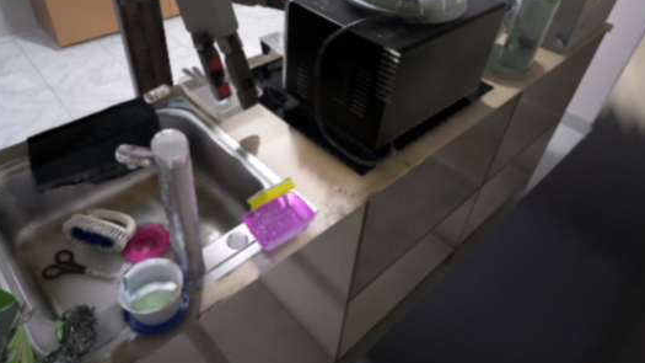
1. Tell me the distance between the chrome tap @ x=182, y=240 and the pink sponge holder @ x=274, y=214. Report lengths in metres. Answer in JSON.
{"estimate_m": 0.234}
2. How wide should I open the fingers to get around the cup @ x=151, y=302? Report lengths in metres. Answer in JSON.
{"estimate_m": 0.100}
3. I'm wondering how far the black cloth @ x=118, y=122 is from the steel wool scrubber @ x=73, y=329. Report lengths in metres. Answer in JSON.
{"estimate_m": 0.565}
